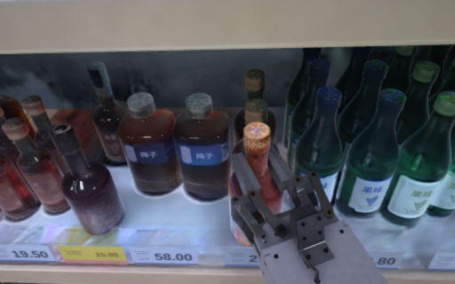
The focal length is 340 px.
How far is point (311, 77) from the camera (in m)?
0.46
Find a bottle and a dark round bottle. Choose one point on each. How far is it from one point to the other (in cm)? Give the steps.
Bottle: pixel (205, 168), depth ~ 52.6 cm
Dark round bottle: pixel (81, 193), depth ~ 45.6 cm
Difference across the image ~ 16.4 cm
Depth difference = 52.6 - 45.6 = 7.0 cm
Total distance = sqrt(difference across the image**2 + depth difference**2) = sqrt(16.4**2 + 7.0**2) = 17.8 cm
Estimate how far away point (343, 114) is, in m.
0.51
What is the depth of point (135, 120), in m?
0.51
